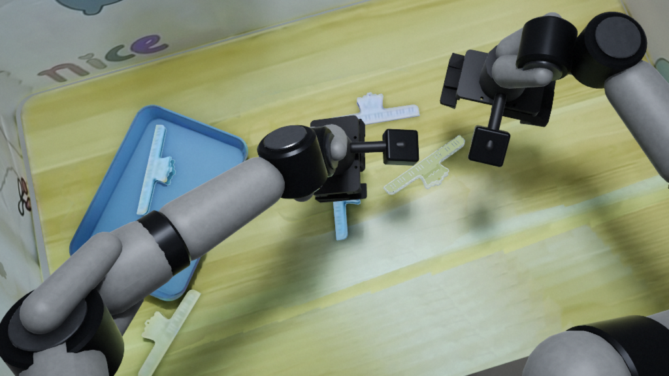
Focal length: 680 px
Query: depth from camera for the pale yellow bag clip located at [159, 325]
Answer in cm.
Result: Approx. 98.6 centimeters.
Query: I want to know how far the clear yellow bag clip located at [428, 171] is from the camera. Answer in cm.
Result: Approx. 103.5 centimeters.
Query: Quick one: depth of the blue bag clip located at [341, 211]? Answer in cm.
Result: Approx. 102.7 centimeters.
Query: Distance of the lilac bag clip located at [368, 111] from the lens? Answer in cm.
Result: Approx. 106.5 centimeters.
Query: Compute the depth difference, the surface at [602, 191] minus the surface at [649, 365]. Answer in cm.
Result: Approx. 54.9 centimeters.
